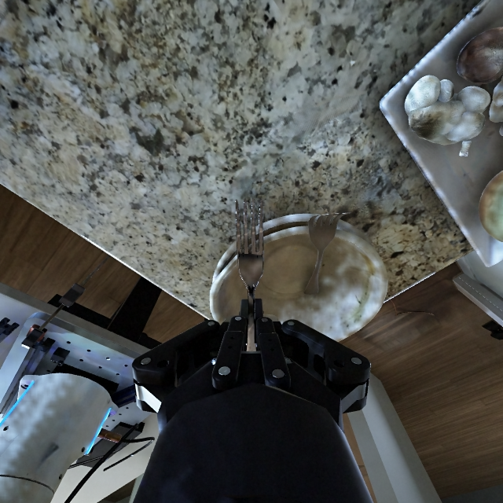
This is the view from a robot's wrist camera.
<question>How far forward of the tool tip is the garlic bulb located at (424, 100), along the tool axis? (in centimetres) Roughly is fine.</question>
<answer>I'd say 2cm.</answer>
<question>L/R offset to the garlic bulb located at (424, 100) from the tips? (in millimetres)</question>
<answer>142mm to the right or so.</answer>
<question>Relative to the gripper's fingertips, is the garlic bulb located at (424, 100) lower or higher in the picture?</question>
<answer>The garlic bulb located at (424, 100) is higher in the picture.</answer>
